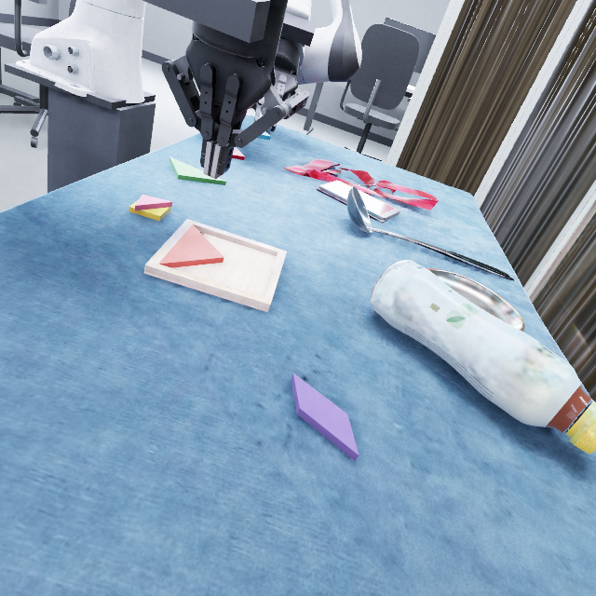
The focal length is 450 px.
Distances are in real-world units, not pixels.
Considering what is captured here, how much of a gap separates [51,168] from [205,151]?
59.5 centimetres

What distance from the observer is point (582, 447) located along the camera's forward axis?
34.2 centimetres

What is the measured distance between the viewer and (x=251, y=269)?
0.454 m

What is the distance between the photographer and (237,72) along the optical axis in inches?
15.50

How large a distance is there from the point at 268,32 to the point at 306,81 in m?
0.591

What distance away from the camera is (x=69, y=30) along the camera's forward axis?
773mm

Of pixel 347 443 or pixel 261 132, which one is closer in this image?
pixel 347 443

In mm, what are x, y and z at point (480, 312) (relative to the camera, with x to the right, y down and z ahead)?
(162, 13, 395)

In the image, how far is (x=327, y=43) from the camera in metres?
0.848

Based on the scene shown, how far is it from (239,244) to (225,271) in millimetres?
66

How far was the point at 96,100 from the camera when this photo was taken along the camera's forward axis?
2.594ft

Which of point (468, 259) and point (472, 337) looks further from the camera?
point (468, 259)

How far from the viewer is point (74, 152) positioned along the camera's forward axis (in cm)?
86.1

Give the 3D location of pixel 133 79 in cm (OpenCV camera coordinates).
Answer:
(-30.6, -40.6, 83.2)

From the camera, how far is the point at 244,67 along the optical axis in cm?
39.0

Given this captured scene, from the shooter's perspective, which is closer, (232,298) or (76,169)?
(232,298)

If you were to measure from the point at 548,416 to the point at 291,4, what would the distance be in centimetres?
70.9

